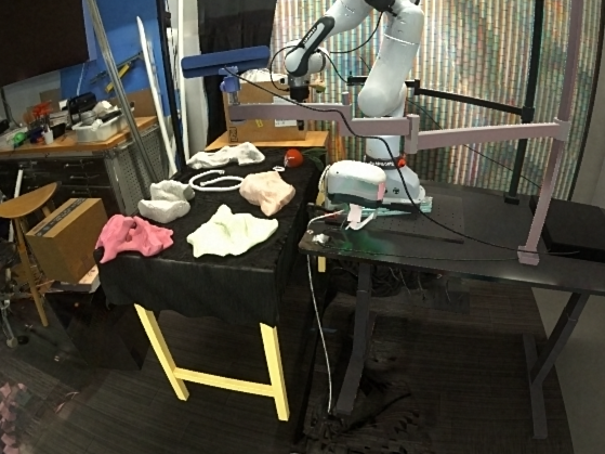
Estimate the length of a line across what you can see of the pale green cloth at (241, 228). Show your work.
Physical size ≈ 25.5 cm
Edges: (193, 232), (278, 226)
Size in pixels = √((278 - 193)² + (232 - 226)²) = 85 px
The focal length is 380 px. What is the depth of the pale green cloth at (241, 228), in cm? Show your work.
Depth = focal length · physical size / size in pixels = 380 · 25.5 / 85 = 114.0 cm
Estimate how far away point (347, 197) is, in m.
1.079
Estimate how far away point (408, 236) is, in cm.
114.8
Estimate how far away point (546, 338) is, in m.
1.776
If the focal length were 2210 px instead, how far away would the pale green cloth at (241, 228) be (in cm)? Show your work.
Depth = focal length · physical size / size in pixels = 2210 · 25.5 / 85 = 663.0 cm
